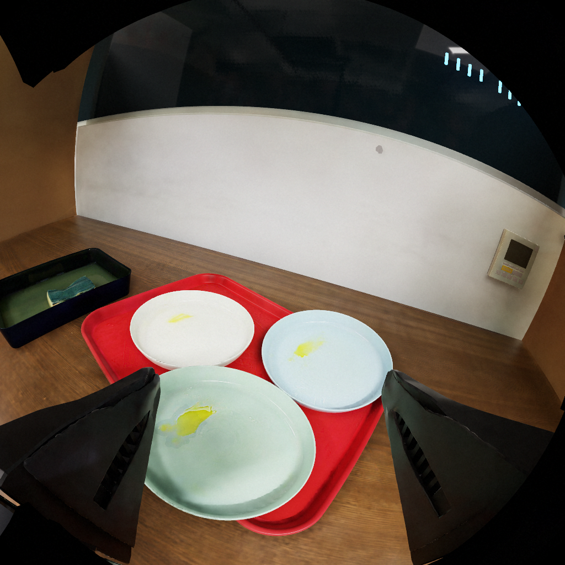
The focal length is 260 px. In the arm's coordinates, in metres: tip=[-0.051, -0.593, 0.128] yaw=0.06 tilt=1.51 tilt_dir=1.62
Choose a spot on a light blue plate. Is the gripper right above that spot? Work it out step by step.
Light blue plate: at (330, 377)
Spot straight below the gripper: (244, 499)
Gap right in the image ≈ 0.097 m
Gap up in the image ≈ 0.171 m
Image right, in the arm's axes = (cos(yaw), sin(yaw)) = (cos(0.06), sin(0.06)) = (0.998, 0.060)
Image up, in the arm's axes = (-sin(yaw), cos(yaw)) = (-0.060, 0.998)
Move = gap right × image right + gap up × image up = 0.097 × (0.998, 0.060) + 0.171 × (-0.060, 0.998) = (0.087, 0.176) m
Goal = tip + move = (-0.051, -0.593) + (0.087, 0.176) = (0.036, -0.417) m
Distance to move = √(0.087² + 0.176²) = 0.196 m
Lined up (within 0.02 m)? 0.196 ≥ 0.02, so no
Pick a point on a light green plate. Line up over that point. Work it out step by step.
Light green plate: at (207, 463)
Spot straight below the gripper: (244, 499)
Gap right in the image ≈ -0.037 m
Gap up in the image ≈ 0.030 m
Image right, in the arm's axes = (cos(yaw), sin(yaw)) = (cos(0.06), sin(0.06)) = (0.998, 0.060)
Image up, in the arm's axes = (-sin(yaw), cos(yaw)) = (-0.060, 0.998)
Move = gap right × image right + gap up × image up = -0.037 × (0.998, 0.060) + 0.030 × (-0.060, 0.998) = (-0.039, 0.028) m
Goal = tip + move = (-0.051, -0.593) + (-0.039, 0.028) = (-0.090, -0.565) m
Distance to move = √((-0.039)² + 0.028²) = 0.048 m
Lined up already (within 0.02 m)? 0.048 ≥ 0.02, so no
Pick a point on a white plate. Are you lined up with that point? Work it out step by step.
White plate: at (183, 319)
Spot straight below the gripper: (244, 499)
Gap right in the image ≈ -0.127 m
Gap up in the image ≈ 0.258 m
Image right, in the arm's axes = (cos(yaw), sin(yaw)) = (cos(0.06), sin(0.06)) = (0.998, 0.060)
Image up, in the arm's axes = (-sin(yaw), cos(yaw)) = (-0.060, 0.998)
Move = gap right × image right + gap up × image up = -0.127 × (0.998, 0.060) + 0.258 × (-0.060, 0.998) = (-0.142, 0.250) m
Goal = tip + move = (-0.051, -0.593) + (-0.142, 0.250) = (-0.193, -0.343) m
Distance to move = √((-0.142)² + 0.250²) = 0.288 m
Lined up (within 0.02 m)? 0.288 ≥ 0.02, so no
